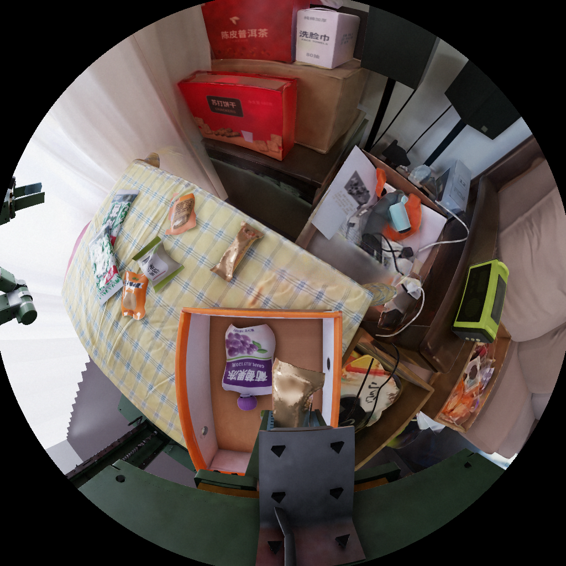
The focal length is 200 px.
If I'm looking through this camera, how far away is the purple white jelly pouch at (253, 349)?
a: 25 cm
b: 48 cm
a

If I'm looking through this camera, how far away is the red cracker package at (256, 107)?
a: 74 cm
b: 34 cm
b

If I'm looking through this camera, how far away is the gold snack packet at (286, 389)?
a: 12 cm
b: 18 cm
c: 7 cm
a

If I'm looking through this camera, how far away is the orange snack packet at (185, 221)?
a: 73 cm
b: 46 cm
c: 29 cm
c

